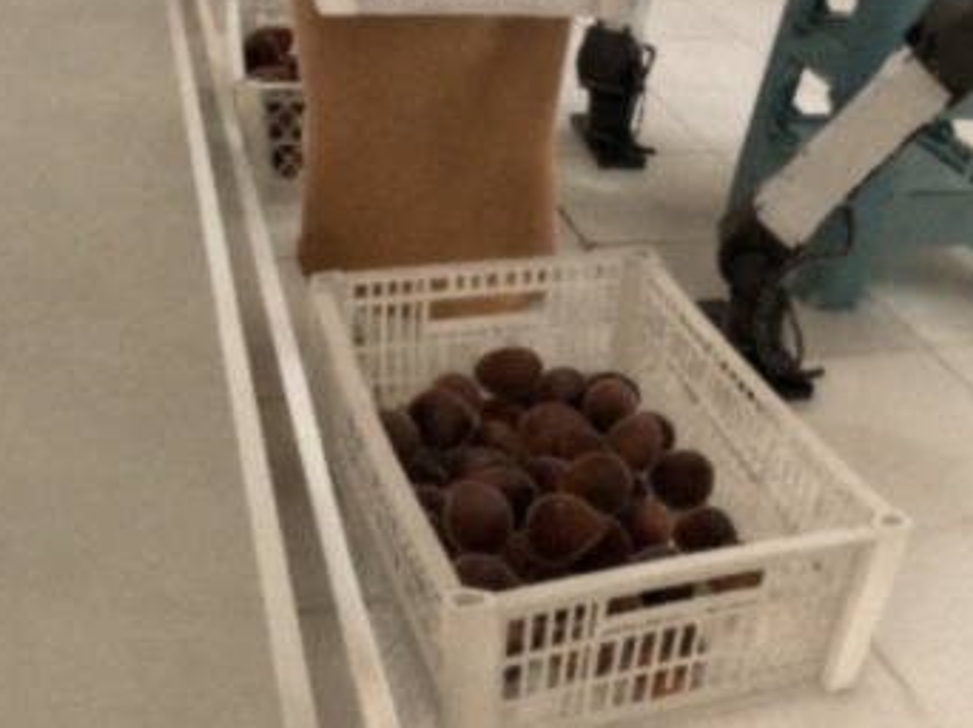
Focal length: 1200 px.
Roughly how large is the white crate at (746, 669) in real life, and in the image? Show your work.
True size ~ 35.7 cm
Edge pixels: (358, 533), (806, 426)
Size in the image = sqrt((806 - 358)**2 + (533 - 426)**2) = 461 px
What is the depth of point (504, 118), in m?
1.157
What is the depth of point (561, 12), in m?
1.044
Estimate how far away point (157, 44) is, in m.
1.897
